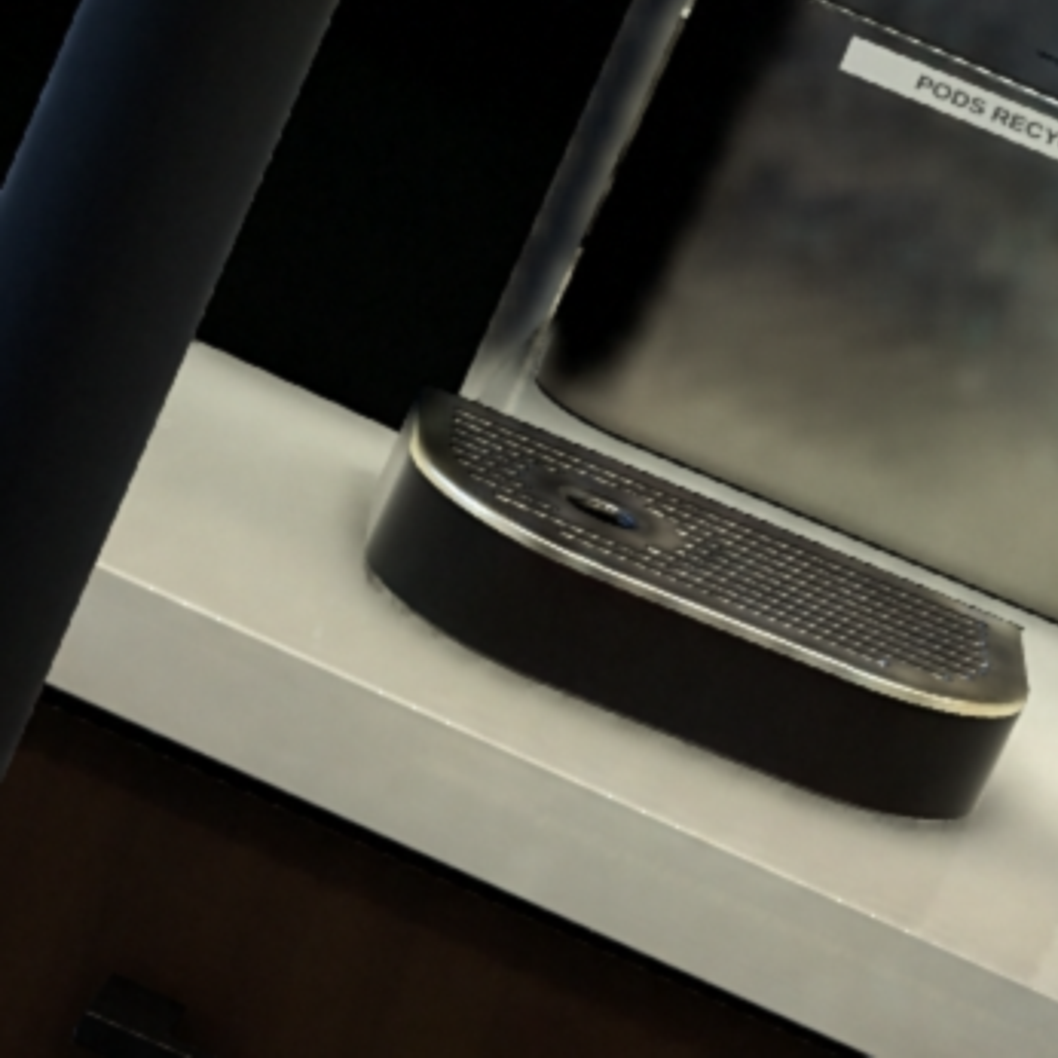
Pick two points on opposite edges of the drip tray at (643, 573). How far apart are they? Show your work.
Real span ≈ 20.3 cm
Opposite edges: (376, 488), (1005, 747)
Span in pixels = √((1005 − 376)² + (747 − 488)²) = 680 px
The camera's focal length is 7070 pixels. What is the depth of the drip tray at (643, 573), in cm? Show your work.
Depth = focal length × real span ÷ span in pixels = 7070 × 20.3 ÷ 680 = 211.1 cm
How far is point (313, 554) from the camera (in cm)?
211.0
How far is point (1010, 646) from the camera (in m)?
2.184
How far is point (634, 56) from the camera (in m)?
2.344
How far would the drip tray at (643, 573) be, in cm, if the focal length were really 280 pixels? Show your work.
Depth = focal length × real span ÷ span in pixels = 280 × 20.3 ÷ 680 = 8.4 cm
